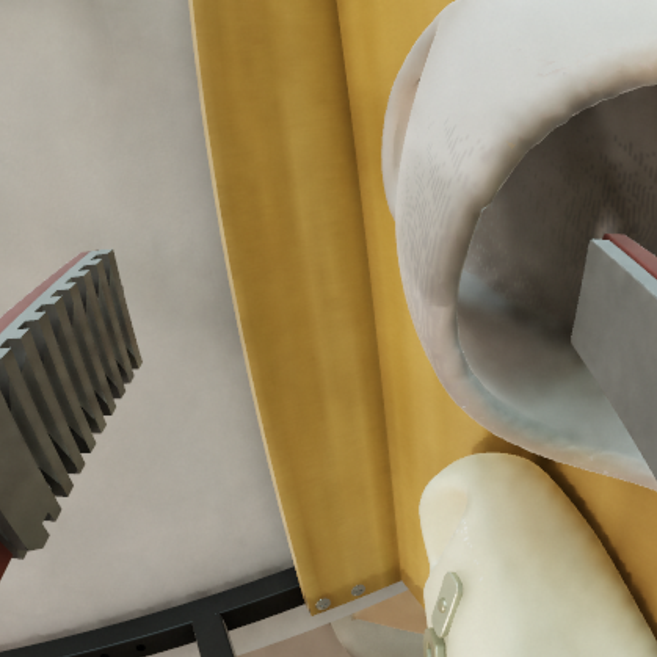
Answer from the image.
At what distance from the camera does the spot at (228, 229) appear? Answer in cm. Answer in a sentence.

It's about 26.1 centimeters away.

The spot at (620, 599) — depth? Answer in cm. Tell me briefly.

Roughly 13.3 centimeters.

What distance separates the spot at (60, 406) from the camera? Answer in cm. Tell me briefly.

5.5 centimeters from the camera.

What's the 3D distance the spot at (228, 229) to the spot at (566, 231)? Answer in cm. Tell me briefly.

Just about 18.2 centimeters.

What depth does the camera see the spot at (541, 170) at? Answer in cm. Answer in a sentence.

I'd say 12.9 centimeters.

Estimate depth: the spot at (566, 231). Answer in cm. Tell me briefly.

Somewhere near 12.5 centimeters.

